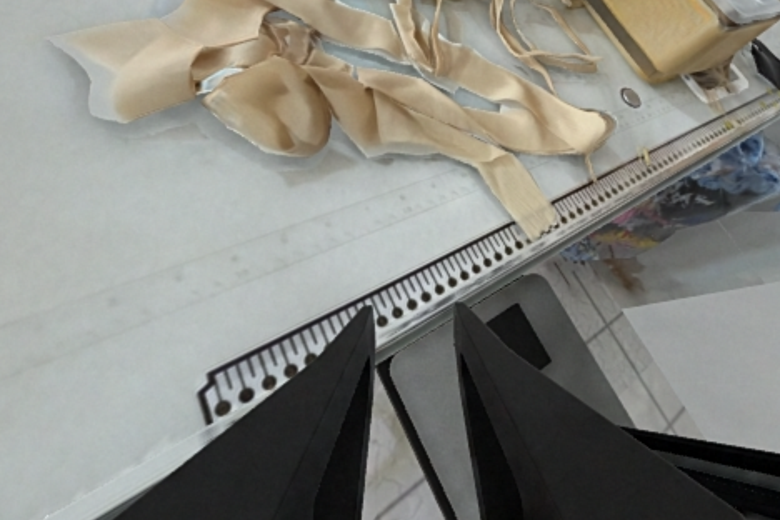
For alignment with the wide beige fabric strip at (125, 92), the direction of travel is left.
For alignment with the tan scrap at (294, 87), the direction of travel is left.
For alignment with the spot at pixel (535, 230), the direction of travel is right.
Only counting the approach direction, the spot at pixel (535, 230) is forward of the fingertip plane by 0.127 m.
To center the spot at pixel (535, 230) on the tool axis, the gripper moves 0.087 m to the right and 0.037 m down.
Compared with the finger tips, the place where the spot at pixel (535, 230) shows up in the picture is higher.
